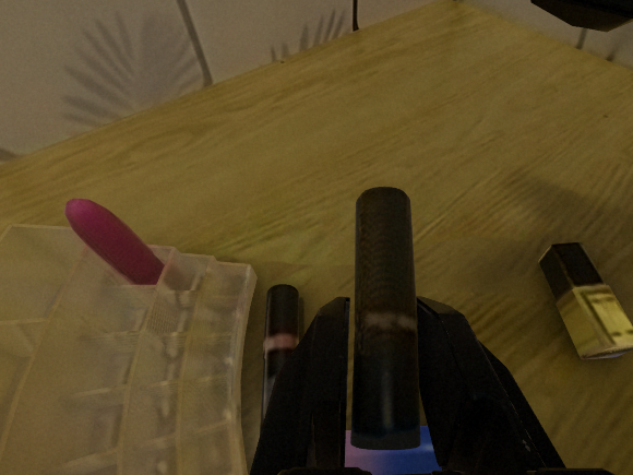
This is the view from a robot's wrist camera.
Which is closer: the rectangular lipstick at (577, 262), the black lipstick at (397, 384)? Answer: The black lipstick
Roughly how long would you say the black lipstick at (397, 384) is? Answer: 3.5 centimeters
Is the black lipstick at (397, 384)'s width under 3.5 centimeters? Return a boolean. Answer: True
